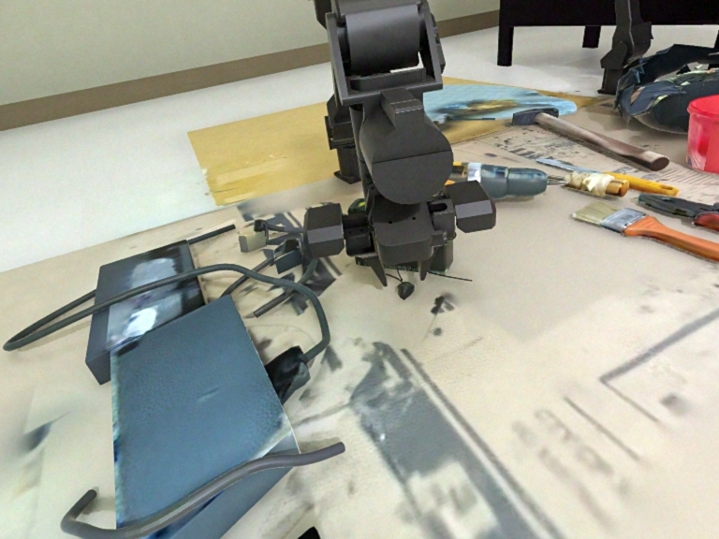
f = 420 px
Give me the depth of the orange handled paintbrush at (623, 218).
0.541 m.
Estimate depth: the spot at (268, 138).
1.195 m.
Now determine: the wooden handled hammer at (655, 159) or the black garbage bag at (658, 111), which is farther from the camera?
The black garbage bag.
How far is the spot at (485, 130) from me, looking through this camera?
0.986 m.
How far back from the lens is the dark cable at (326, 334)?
0.432 m.
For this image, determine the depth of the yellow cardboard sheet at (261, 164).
0.994 m.
